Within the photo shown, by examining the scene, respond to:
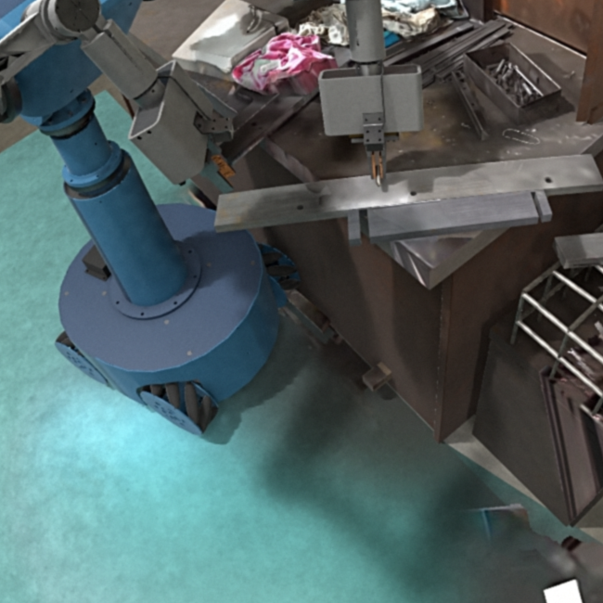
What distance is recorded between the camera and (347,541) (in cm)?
130.5

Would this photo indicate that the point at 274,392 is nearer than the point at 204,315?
No

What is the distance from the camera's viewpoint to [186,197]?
2065mm

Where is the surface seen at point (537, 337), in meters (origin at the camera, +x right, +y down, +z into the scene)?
(0.382, 0.060, 0.922)

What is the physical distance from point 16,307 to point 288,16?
1.325 m

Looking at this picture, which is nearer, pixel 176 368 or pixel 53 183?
pixel 176 368

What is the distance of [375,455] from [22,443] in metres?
1.001

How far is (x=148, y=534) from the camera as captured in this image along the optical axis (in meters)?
1.383

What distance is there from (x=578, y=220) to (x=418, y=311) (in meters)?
0.362

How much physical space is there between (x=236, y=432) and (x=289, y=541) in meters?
0.322

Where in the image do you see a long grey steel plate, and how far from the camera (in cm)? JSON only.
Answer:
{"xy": [392, 189], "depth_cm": 85.8}

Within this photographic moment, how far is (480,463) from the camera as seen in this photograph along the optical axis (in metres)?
1.360

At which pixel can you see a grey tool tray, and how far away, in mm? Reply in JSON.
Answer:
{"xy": [545, 101], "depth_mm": 899}

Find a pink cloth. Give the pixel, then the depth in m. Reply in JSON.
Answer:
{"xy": [281, 66], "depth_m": 1.020}

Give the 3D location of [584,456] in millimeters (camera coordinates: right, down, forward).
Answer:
(510, 285, 979)

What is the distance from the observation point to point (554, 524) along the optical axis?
1234 millimetres

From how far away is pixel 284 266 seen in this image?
159.0cm

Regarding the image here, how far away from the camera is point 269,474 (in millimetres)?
1433

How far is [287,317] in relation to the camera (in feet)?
5.567

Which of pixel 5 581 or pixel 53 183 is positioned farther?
pixel 53 183
